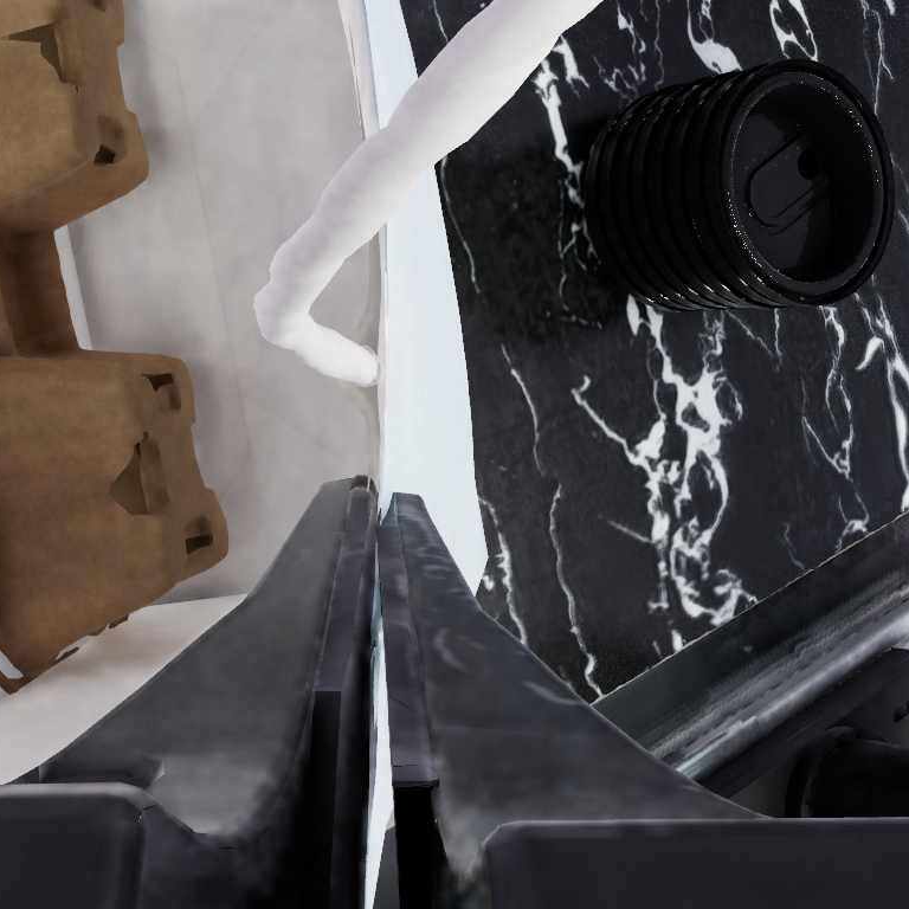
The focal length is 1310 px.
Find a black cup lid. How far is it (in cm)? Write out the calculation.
Pixel: (808, 94)
Opposite edges: (799, 58), (799, 306)
Apparent span = 306 - 58 = 248 px
Real span ≈ 9.2 cm
Distance from the camera = focal length × real span / apparent span = 1310 × 9.2 / 248 = 48.6 cm
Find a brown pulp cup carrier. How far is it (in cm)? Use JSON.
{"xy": [76, 553], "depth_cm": 32.3}
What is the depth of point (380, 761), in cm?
17.7
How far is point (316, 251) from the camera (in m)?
0.09
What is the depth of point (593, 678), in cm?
53.1
